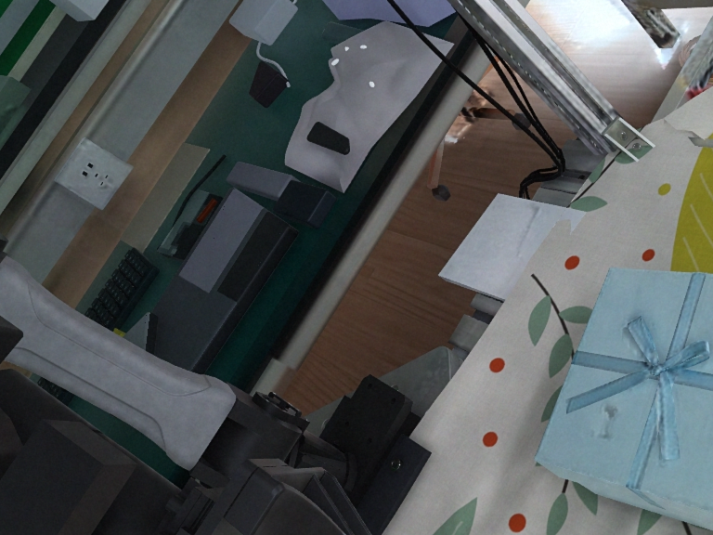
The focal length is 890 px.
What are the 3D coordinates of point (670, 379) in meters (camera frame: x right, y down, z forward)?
(0.197, 0.070, 0.550)

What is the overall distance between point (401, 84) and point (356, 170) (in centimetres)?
11.9

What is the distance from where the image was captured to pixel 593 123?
0.777 m

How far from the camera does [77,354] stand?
63.7 centimetres

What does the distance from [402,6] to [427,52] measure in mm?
125

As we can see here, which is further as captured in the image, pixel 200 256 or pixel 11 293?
pixel 200 256

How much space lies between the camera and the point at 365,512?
0.755 meters

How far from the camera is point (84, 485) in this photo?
0.269m

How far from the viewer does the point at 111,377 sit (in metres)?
0.646

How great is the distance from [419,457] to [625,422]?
22.6 cm

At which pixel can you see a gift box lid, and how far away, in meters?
(686, 416), 0.529 meters

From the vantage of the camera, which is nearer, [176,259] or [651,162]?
[651,162]

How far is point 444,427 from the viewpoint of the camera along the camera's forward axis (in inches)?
29.48

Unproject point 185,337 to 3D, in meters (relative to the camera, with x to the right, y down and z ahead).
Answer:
(-0.221, 0.091, 1.158)

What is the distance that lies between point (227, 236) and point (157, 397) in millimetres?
582

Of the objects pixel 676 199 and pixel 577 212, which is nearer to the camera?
pixel 676 199

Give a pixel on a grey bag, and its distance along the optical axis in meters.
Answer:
[376, 70], 1.128 meters

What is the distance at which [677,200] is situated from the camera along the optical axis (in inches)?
28.23

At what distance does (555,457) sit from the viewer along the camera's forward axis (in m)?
0.584

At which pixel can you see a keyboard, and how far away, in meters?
[117, 312], 1.373 meters
